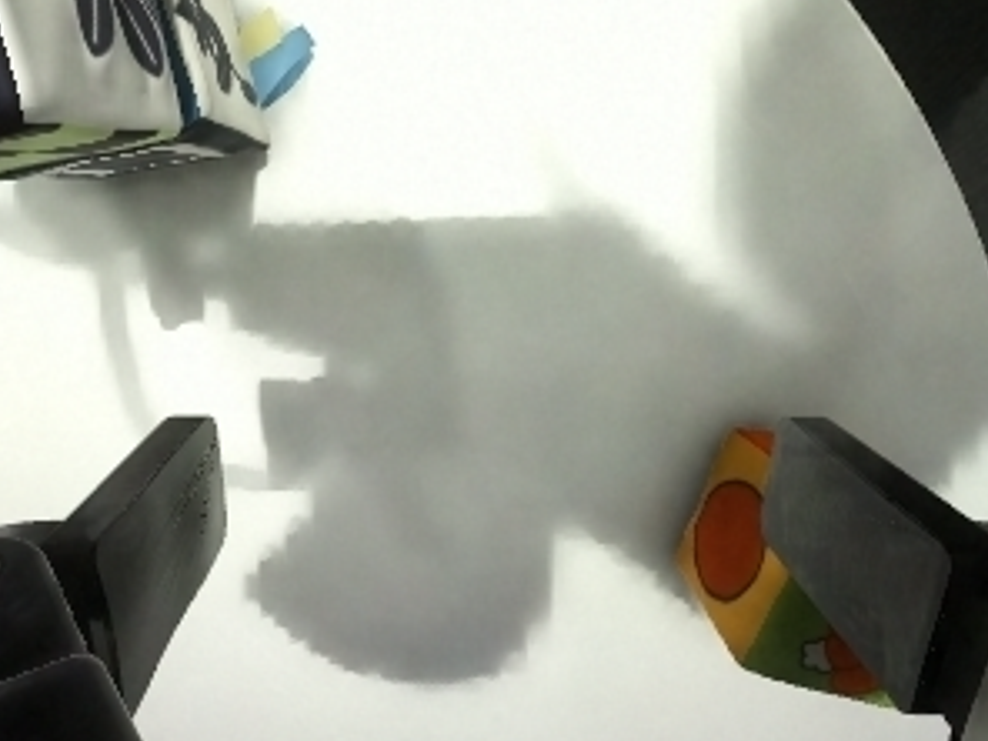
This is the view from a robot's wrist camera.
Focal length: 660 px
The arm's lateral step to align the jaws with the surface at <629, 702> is 9 cm to the right.
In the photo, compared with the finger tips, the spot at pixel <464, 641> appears lower.
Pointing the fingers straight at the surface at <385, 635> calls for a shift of 4 cm to the left and 19 cm down.
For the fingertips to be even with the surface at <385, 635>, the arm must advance 17 cm.
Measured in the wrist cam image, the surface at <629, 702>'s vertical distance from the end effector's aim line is 24 cm down.
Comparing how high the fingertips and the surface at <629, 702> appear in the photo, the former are higher.
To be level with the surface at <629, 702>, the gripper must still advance 17 cm.
